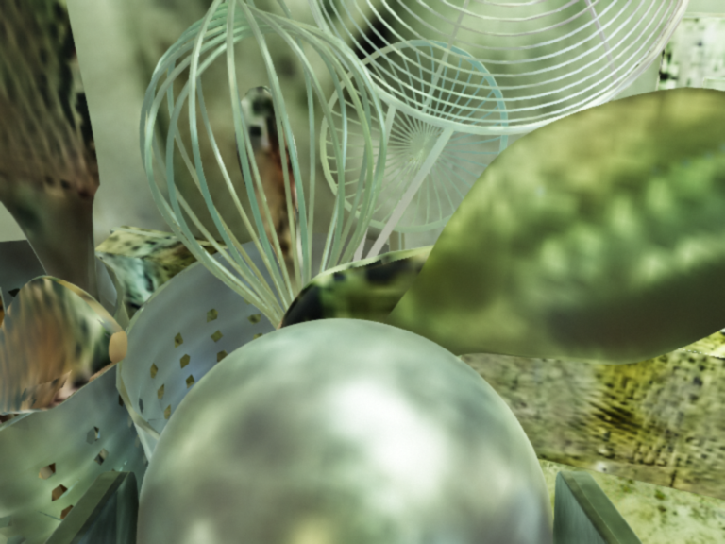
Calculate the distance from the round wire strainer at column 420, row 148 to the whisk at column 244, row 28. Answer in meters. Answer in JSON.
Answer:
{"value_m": 0.102}
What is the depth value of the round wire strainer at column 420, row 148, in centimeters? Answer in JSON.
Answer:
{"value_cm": 28.4}
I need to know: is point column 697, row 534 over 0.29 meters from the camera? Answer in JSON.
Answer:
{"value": true}
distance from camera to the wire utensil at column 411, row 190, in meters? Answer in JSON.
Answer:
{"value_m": 0.255}
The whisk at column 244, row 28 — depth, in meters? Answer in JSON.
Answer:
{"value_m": 0.199}
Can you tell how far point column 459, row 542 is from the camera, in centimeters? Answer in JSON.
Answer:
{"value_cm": 12.1}
